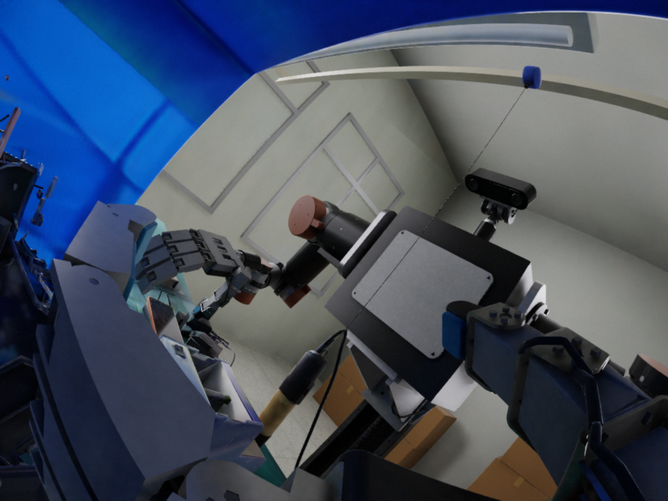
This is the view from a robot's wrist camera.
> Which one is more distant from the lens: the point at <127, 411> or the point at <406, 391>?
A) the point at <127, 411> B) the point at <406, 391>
B
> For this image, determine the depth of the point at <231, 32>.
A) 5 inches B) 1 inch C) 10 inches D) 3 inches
C
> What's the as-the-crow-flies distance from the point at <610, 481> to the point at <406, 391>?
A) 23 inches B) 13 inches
A
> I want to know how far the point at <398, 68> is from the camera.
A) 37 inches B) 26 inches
A
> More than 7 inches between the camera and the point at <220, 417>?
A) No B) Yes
B
